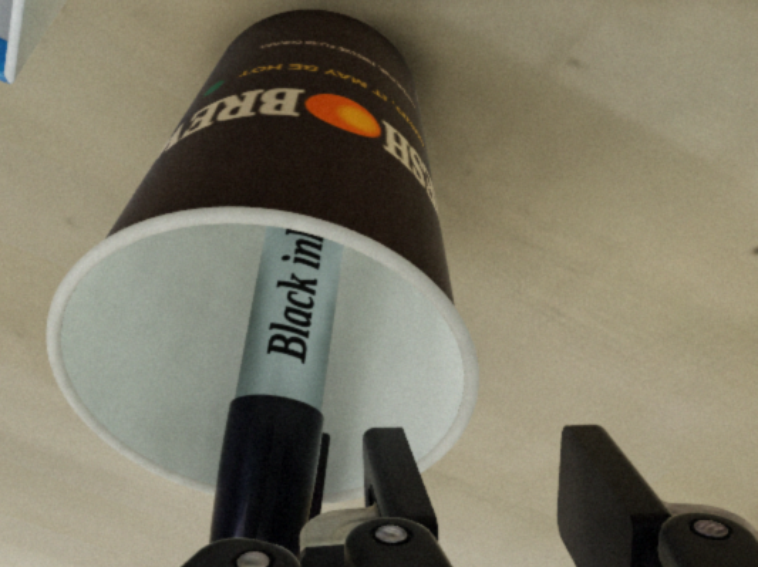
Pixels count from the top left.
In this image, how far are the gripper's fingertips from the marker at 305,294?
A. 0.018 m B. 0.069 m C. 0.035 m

B

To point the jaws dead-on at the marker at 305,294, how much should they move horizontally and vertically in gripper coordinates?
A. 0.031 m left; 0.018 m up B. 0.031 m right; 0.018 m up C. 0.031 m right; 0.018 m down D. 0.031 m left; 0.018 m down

A

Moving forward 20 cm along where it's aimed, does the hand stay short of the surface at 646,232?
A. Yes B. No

B

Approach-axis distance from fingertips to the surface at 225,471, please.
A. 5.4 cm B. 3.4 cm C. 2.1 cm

B

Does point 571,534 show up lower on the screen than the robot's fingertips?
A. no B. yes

B

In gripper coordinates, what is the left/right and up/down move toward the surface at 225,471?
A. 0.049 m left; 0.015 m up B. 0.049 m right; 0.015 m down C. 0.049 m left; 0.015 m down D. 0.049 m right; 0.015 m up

C

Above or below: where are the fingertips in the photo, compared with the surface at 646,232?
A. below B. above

A

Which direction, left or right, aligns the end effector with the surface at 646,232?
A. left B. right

B

